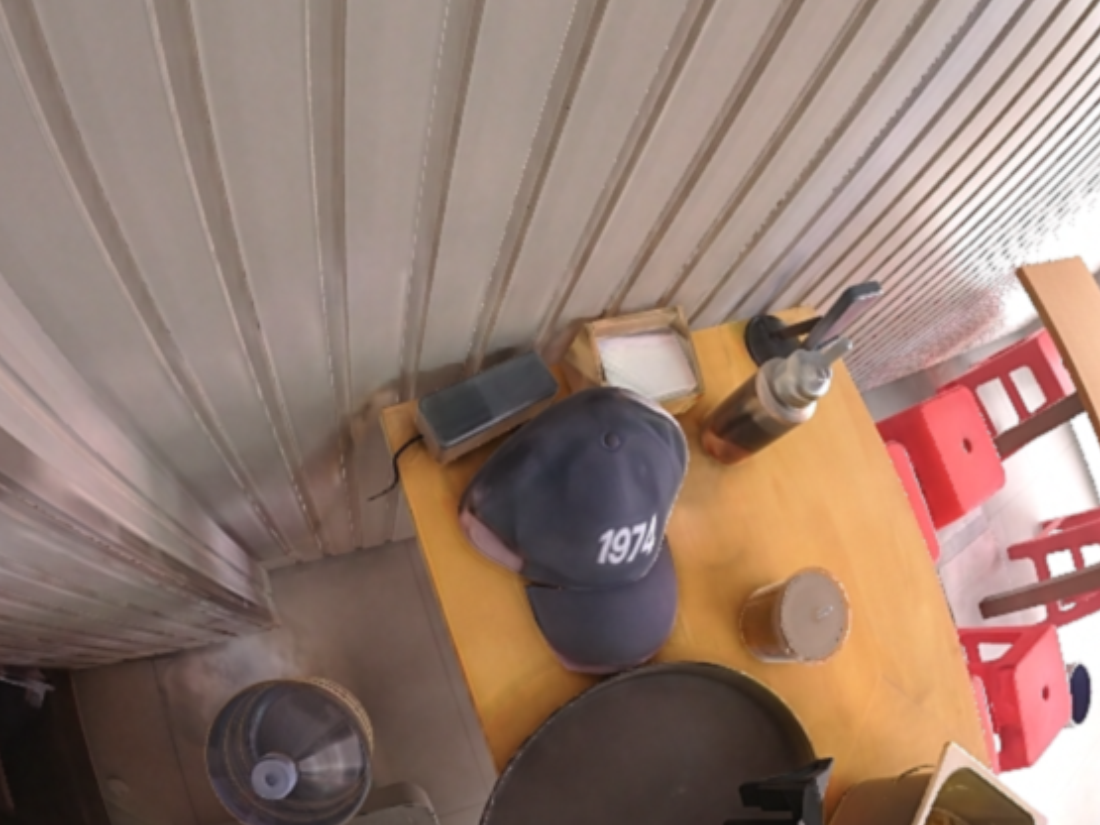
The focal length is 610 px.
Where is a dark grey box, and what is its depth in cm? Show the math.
Pixel: (450, 419)
Endpoints: (422, 435), (550, 371)
Apparent span = √((550 − 422)² + (435 − 371)²) = 143 px
Physical span ≈ 13.5 cm
Distance from the camera = focal length × physical span / apparent span = 610 × 13.5 / 143 = 57.6 cm
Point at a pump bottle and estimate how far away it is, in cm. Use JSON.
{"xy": [756, 401], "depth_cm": 51.9}
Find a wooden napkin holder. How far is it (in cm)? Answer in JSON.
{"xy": [585, 361], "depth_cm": 57.3}
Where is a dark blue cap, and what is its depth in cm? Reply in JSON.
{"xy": [528, 500], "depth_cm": 49.7}
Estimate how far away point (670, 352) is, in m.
0.587
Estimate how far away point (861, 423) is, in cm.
67.2
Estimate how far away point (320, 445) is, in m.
0.668
